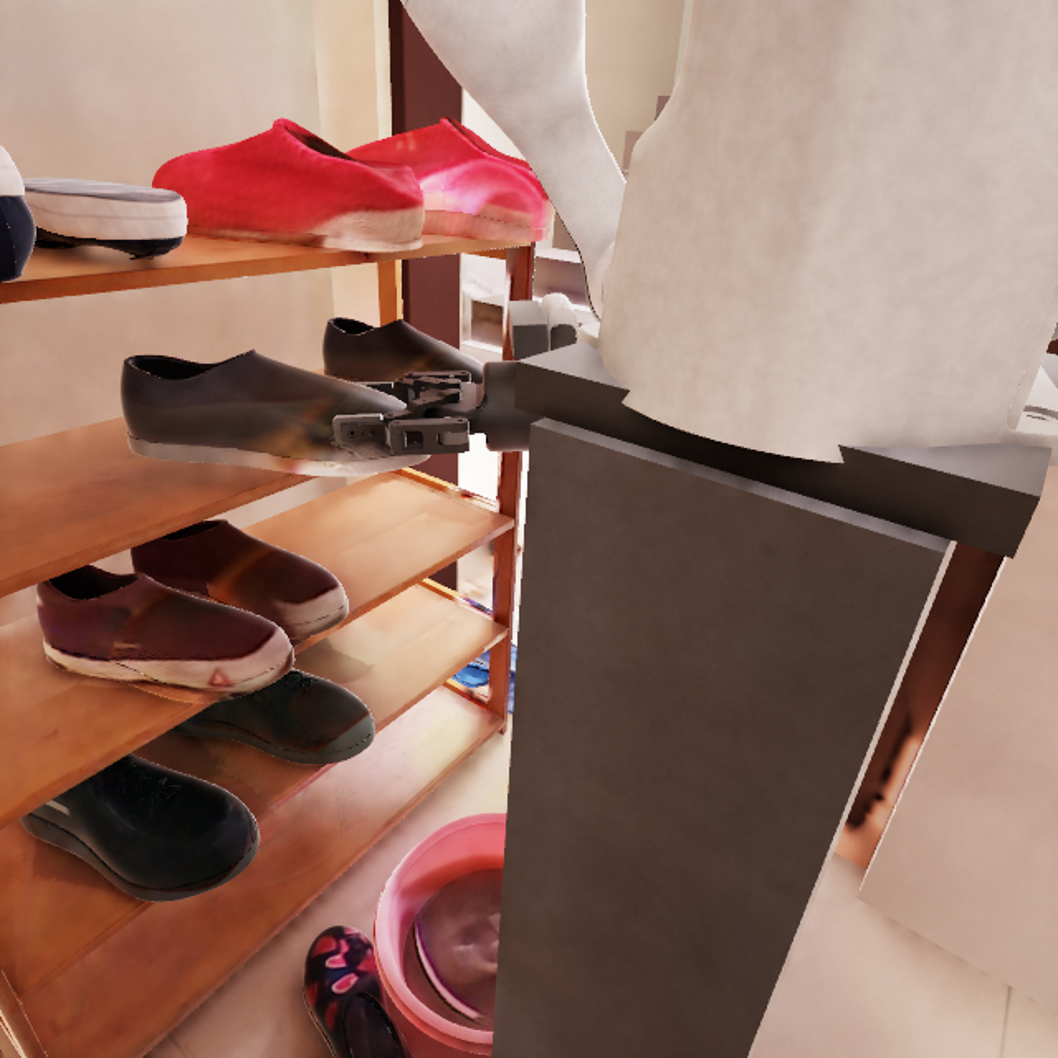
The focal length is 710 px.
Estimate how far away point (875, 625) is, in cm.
20.9
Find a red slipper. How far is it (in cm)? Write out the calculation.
Position in the image: (271, 202)
Edge pixels: (157, 171), (421, 192)
Apparent span = √((421 − 157)² + (192 − 171)²) = 265 px
Physical span ≈ 23.5 cm
Distance from the camera = focal length × physical span / apparent span = 710 × 23.5 / 265 = 63.0 cm
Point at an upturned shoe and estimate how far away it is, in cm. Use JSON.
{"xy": [66, 204], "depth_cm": 45.8}
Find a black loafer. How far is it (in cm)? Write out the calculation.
Position in the image: (230, 414)
Edge pixels: (269, 469), (280, 362)
Apparent span = √((280 − 269)² + (469 − 362)²) = 108 px
Physical span ≈ 8.6 cm
Distance from the camera = focal length × physical span / apparent span = 710 × 8.6 / 108 = 56.5 cm
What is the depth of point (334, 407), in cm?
55.4
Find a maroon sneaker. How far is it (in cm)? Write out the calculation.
Position in the image: (123, 625)
Edge pixels: (36, 603), (287, 672)
Apparent span = √((287 − 36)² + (672 − 603)²) = 260 px
Physical span ≈ 23.5 cm
Distance from the camera = focal length × physical span / apparent span = 710 × 23.5 / 260 = 64.2 cm
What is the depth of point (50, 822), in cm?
68.6
